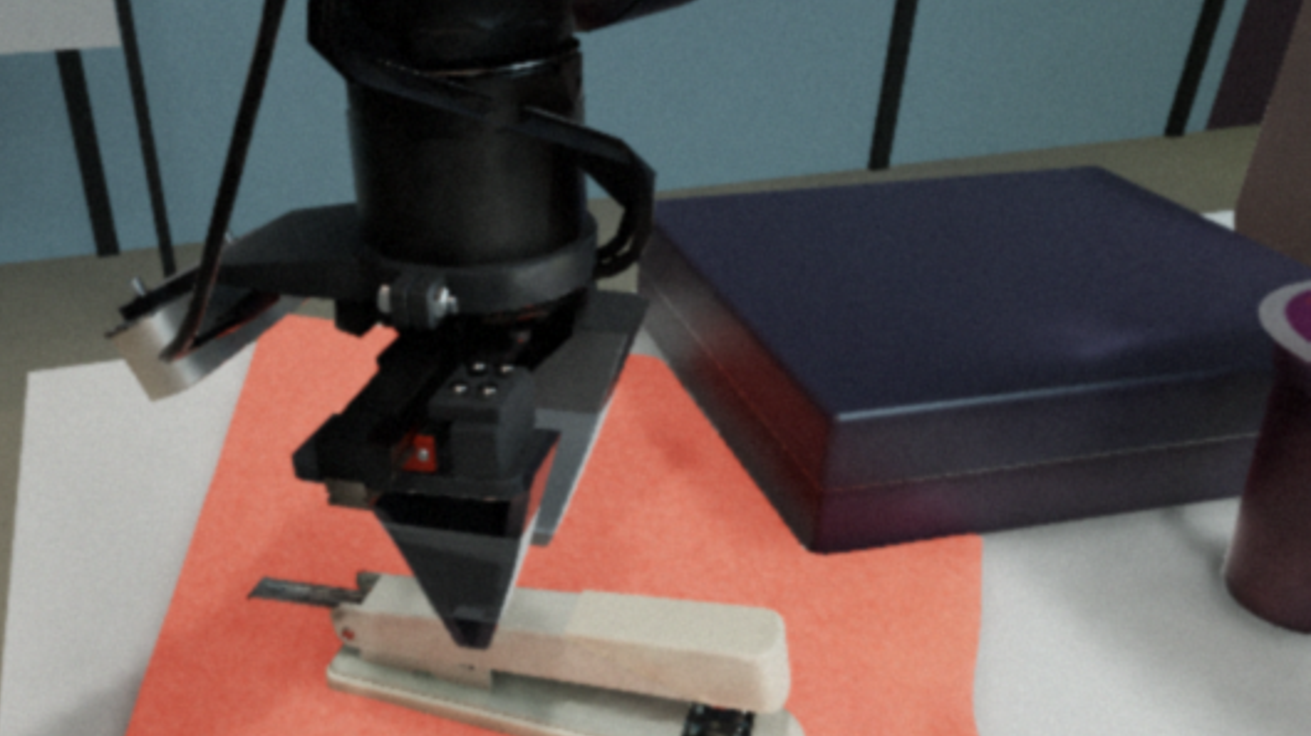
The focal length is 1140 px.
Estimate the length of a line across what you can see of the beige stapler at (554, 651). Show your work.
True size ≈ 18.7 cm
Opposite edges: (261, 579), (782, 707)
Size in the image = √((782 − 261)² + (707 − 579)²) = 536 px
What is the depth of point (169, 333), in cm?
29.8
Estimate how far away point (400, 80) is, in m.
0.242
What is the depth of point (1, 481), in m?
1.885
